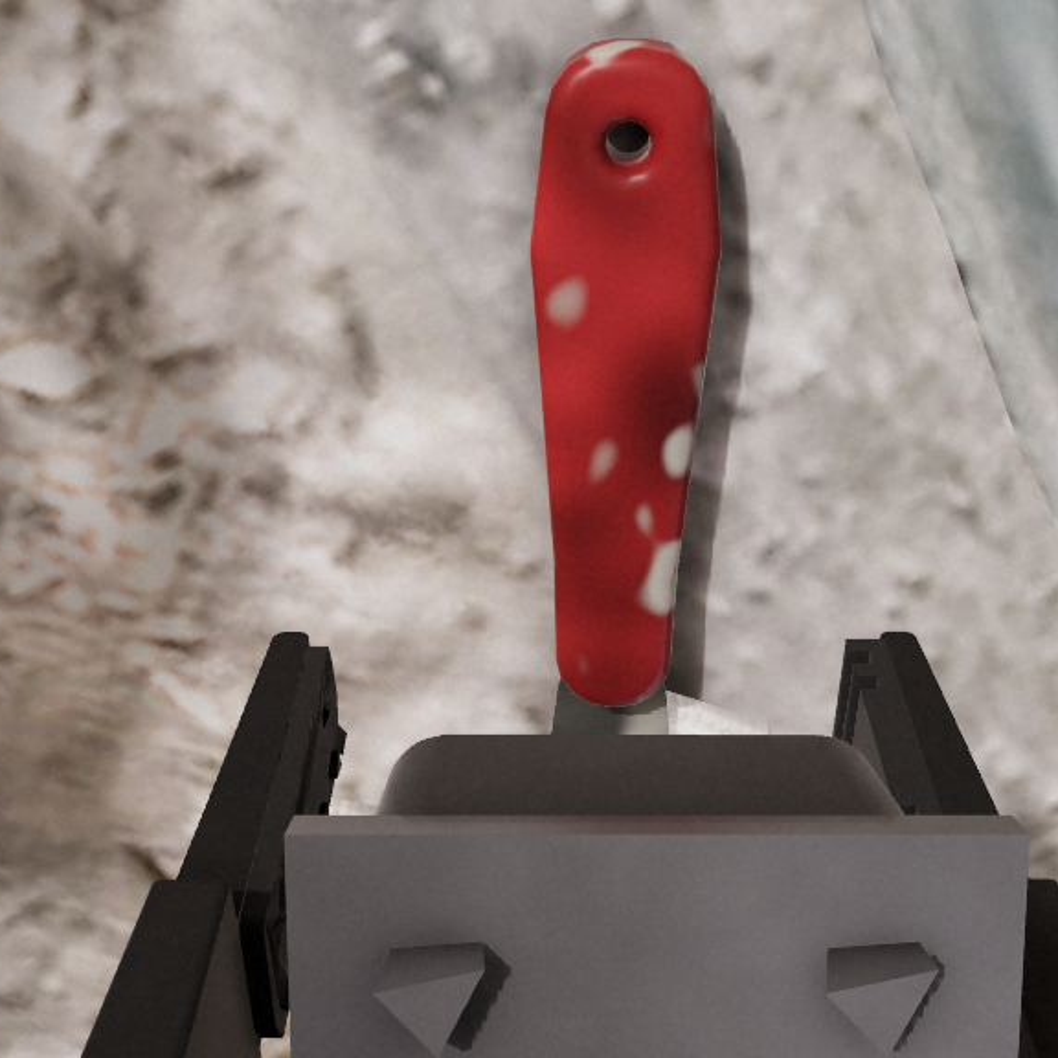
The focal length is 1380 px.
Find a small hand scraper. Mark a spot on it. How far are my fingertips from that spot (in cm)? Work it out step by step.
Where the fingertips would meet: at (593, 696), depth ≈ 14.5 cm
Small hand scraper: at (607, 230), depth ≈ 18.3 cm
Ahead = object depth - fingertip depth = 18.3 - 14.5 = 3.8 cm
Right of the fingertips ≈ 0.3 cm
Down from the fingertips ≈ -5.7 cm
Straight-line distance = √(ahead² + right² + down²) = √(3.8² + 0.3² + (-5.7)²) = 6.9 cm
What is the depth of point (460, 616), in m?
0.232
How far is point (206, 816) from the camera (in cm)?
11.9
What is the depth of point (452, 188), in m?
0.190
